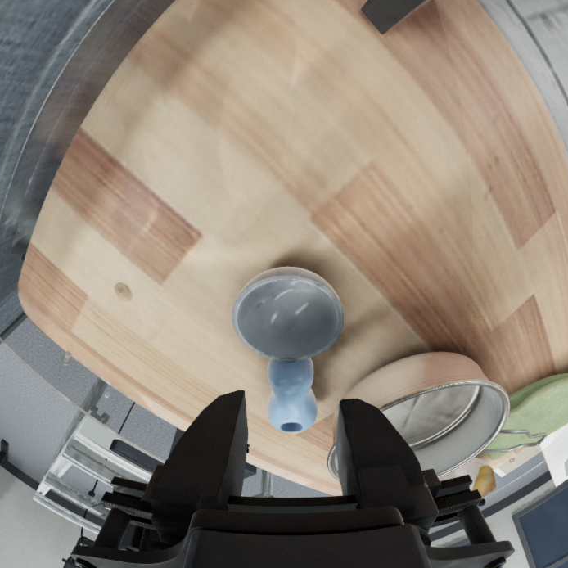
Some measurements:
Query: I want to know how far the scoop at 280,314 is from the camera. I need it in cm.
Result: ~11.4 centimeters
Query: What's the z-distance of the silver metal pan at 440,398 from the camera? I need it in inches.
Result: ~5.6 inches
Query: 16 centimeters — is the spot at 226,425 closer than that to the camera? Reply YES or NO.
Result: YES
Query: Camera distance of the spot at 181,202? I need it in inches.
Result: ~3.9 inches
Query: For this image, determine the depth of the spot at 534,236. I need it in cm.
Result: ~10.0 centimeters
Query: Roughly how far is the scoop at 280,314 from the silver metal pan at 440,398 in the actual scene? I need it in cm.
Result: ~10.5 centimeters
